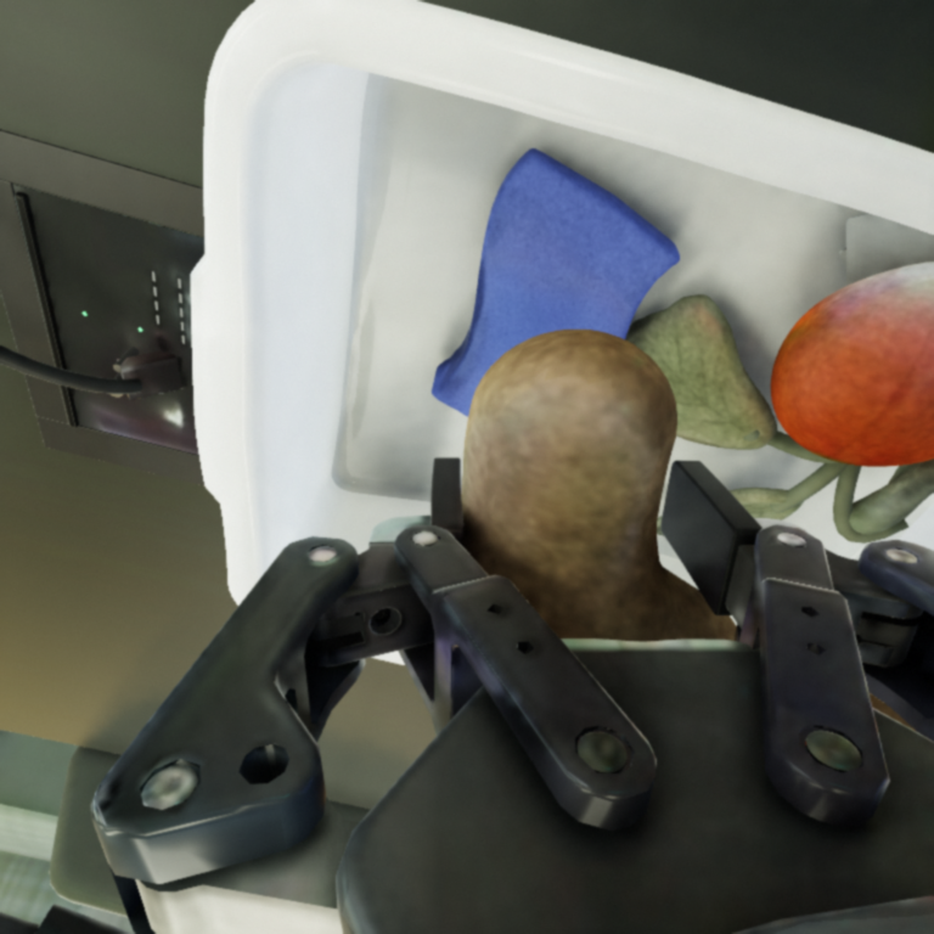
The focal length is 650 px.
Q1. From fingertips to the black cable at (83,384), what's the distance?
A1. 0.248 meters, roughly.

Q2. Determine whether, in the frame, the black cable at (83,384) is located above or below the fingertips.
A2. The black cable at (83,384) appears above the fingertips in the frame.

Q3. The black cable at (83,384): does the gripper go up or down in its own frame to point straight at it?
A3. Move the gripper down.

